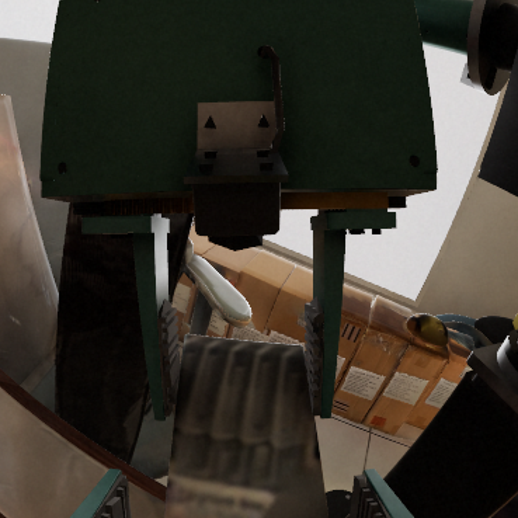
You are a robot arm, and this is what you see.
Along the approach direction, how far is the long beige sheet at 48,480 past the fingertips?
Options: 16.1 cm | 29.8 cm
16.1 cm
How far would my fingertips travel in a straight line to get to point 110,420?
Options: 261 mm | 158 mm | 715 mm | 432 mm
432 mm
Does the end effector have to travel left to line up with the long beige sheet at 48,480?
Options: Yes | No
Yes
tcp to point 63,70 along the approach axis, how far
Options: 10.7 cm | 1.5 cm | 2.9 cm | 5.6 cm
1.5 cm
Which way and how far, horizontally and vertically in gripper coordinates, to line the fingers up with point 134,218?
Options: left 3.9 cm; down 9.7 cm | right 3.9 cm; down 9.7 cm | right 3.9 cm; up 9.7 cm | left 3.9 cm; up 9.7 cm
left 3.9 cm; up 9.7 cm
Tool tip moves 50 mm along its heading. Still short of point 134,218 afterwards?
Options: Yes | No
No
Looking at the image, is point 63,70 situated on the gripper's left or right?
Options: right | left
left
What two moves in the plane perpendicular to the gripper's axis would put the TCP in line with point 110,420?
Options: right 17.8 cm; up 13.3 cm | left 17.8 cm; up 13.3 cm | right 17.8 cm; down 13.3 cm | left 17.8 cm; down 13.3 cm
left 17.8 cm; down 13.3 cm
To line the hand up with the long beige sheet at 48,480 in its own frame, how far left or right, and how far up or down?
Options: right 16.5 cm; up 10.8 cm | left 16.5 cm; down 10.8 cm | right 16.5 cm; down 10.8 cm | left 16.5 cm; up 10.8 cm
left 16.5 cm; down 10.8 cm
